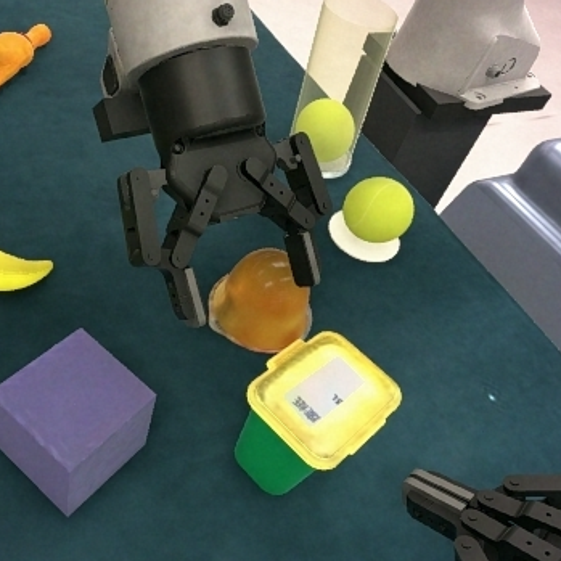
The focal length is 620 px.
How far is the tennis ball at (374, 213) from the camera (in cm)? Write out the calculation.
Physical span: about 6.3 cm
Opposite edges: (353, 234), (403, 185)
Apparent span = sqrt((403 - 353)^2 + (234 - 185)^2) = 70 px
Distance = focal length * physical span / apparent span = 620 * 6.3 / 70 = 55.8 cm
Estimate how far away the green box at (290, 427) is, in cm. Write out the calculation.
Physical span: about 11.2 cm
Opposite edges: (246, 472), (363, 355)
Apparent span = sqrt((363 - 246)^2 + (472 - 355)^2) = 165 px
Distance = focal length * physical span / apparent span = 620 * 11.2 / 165 = 42.1 cm
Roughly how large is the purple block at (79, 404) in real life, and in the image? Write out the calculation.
Physical span: about 9.4 cm
Opposite edges: (17, 467), (121, 363)
Apparent span = sqrt((121 - 17)^2 + (467 - 363)^2) = 147 px
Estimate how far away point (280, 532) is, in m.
0.409
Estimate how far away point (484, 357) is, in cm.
54.4
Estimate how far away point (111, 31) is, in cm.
40.0
